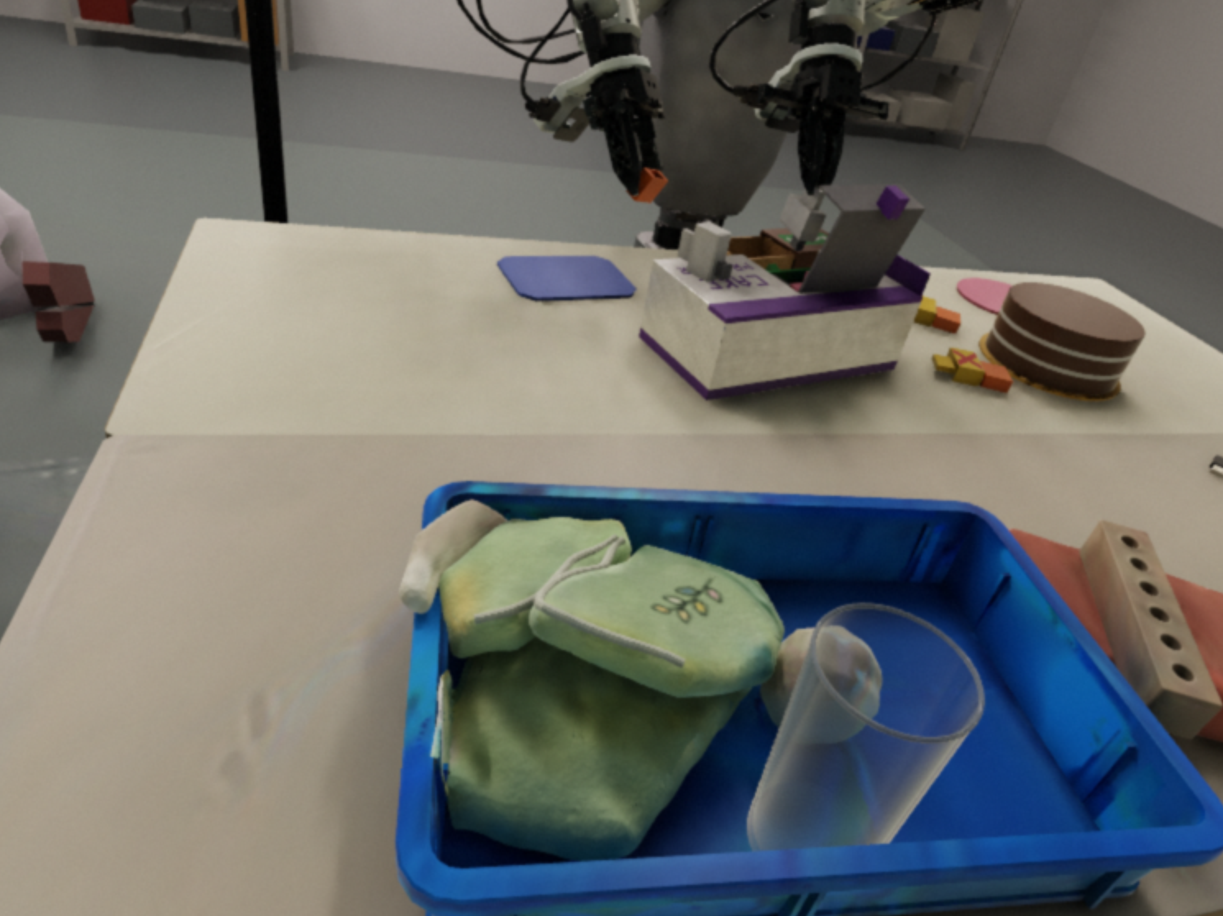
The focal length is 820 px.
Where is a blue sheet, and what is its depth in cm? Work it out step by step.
Location: (593, 283)
Edges: (507, 279), (628, 279)
Size in the image = 628 - 507 = 121 px
True size ≈ 13.6 cm
Depth = focal length · true size / size in the image = 820 · 13.6 / 121 = 92.2 cm
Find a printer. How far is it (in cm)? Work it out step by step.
Location: (846, 304)
Edges: (643, 312), (920, 267)
Size in the image = √((920 - 643)² + (312 - 267)²) = 281 px
True size ≈ 27.5 cm
Depth = focal length · true size / size in the image = 820 · 27.5 / 281 = 80.2 cm
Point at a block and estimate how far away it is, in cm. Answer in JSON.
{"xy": [1159, 659], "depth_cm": 44.0}
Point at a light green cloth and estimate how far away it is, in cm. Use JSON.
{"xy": [588, 618], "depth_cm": 36.6}
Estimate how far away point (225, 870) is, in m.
0.34
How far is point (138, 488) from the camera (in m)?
0.52
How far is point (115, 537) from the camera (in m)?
0.48
